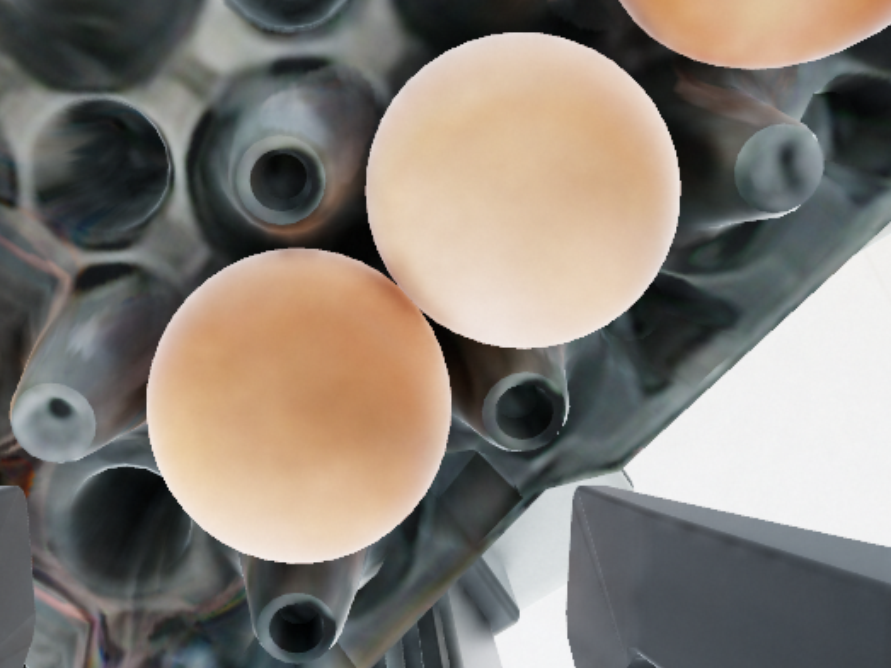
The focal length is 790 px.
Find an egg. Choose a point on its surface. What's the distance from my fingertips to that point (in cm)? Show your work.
Where the fingertips would meet: at (300, 556), depth ≈ 7.0 cm
Egg: at (503, 193), depth ≈ 7.7 cm
Ahead = object depth − fingertip depth = 7.7 − 7.0 = 0.7 cm
Right of the fingertips ≈ 1.9 cm
Down from the fingertips ≈ -3.3 cm
Straight-line distance = √(ahead² + right² + down²) = √(0.7² + 1.9² + (-3.3)²) = 3.9 cm
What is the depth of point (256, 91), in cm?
11.8
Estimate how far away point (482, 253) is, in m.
0.079
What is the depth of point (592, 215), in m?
0.077
